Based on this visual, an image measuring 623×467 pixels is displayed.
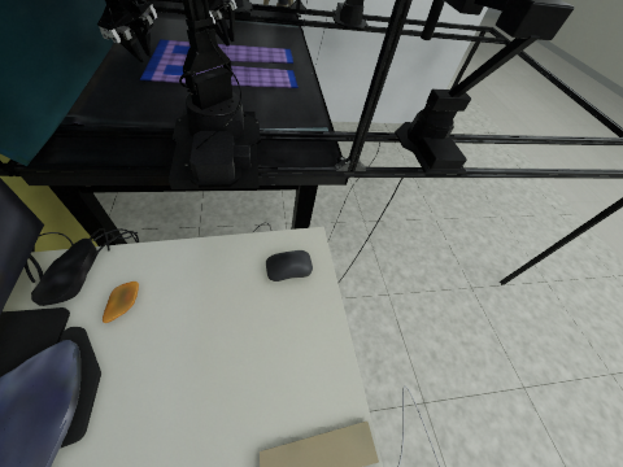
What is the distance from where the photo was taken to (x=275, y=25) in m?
1.274

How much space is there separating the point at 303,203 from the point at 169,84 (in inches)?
22.15

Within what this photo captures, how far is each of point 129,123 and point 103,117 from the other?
92 mm

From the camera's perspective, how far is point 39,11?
0.656m

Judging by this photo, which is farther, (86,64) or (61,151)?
(86,64)

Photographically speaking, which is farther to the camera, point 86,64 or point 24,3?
point 86,64

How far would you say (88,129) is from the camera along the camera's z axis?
665mm

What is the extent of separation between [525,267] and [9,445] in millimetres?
1708

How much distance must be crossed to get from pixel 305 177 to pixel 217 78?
28.4cm

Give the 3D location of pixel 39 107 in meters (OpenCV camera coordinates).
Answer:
(-0.634, -0.294, 0.627)

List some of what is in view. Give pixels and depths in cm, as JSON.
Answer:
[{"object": "power adapter", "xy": [77, 265], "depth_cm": 46.3}, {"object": "computer mouse", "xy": [299, 261], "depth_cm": 52.5}, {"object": "flat black slab", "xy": [73, 335], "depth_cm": 41.9}]

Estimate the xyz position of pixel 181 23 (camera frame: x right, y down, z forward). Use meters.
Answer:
(-0.549, -0.872, 1.146)

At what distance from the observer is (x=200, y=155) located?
560 millimetres

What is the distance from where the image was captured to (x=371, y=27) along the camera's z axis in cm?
136.1

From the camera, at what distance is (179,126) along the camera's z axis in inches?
26.67

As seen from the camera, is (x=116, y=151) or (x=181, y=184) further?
(x=116, y=151)

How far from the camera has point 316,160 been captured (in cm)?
73.6

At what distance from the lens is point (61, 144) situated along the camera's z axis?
643 mm
